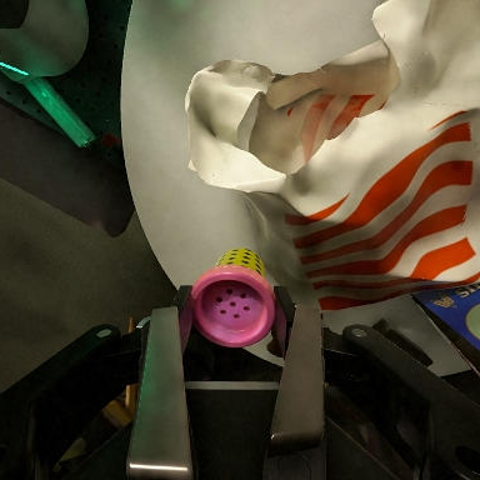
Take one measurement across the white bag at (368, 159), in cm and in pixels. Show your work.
Real size ≈ 36.2 cm
Edge pixels: (368, 45), (368, 304)
Apparent size = 304 − 45 = 259 px
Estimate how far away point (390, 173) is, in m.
0.246
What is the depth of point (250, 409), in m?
0.066
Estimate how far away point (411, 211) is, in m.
0.298
